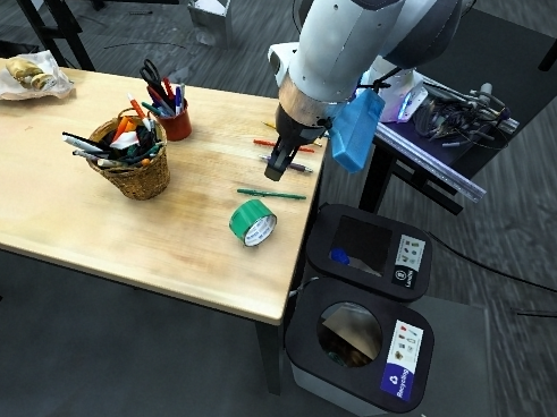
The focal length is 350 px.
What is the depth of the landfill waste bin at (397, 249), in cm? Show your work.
Actual span ≈ 41.4 cm
Edges: (307, 239), (431, 268)
Apparent span = √((431 − 307)² + (268 − 239)²) = 127 px
Distance = focal length × actual span ÷ apparent span = 350 × 41.4 ÷ 127 = 114.1 cm
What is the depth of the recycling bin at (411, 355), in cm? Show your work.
Actual span ≈ 40.1 cm
Edges: (289, 324), (427, 379)
Apparent span = √((427 − 289)² + (379 − 324)²) = 149 px
Distance = focal length × actual span ÷ apparent span = 350 × 40.1 ÷ 149 = 94.2 cm
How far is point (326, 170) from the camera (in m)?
2.141
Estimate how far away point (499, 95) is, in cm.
109.6
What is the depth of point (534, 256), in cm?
174.4
